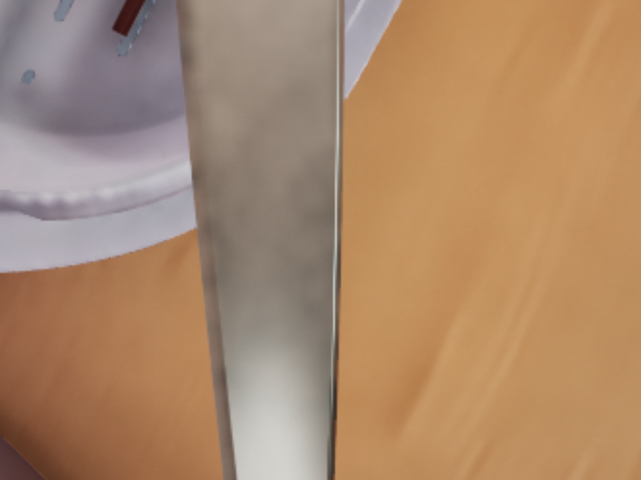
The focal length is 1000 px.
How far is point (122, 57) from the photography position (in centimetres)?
19.5

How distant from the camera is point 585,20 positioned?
9.21 inches

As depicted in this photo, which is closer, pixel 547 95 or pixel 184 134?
pixel 184 134

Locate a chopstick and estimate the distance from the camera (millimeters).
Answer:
(128, 14), 189 millimeters

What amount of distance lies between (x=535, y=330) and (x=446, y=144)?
0.05m

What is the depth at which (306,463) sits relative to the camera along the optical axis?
0.272 feet

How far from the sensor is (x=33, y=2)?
19.3 cm

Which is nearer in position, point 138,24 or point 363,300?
point 138,24

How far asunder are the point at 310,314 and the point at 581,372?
18.4 centimetres

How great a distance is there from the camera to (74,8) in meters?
0.19

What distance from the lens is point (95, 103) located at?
196mm

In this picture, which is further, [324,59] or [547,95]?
[547,95]

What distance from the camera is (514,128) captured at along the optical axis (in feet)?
0.78

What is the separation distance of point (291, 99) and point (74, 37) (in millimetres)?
129

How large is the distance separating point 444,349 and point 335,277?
0.17 meters

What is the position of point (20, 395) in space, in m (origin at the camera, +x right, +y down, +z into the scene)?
(-0.073, 0.038, 0.243)

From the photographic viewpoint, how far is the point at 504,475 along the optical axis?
0.25 m

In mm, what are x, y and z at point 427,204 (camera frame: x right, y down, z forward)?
(25, -9, 240)
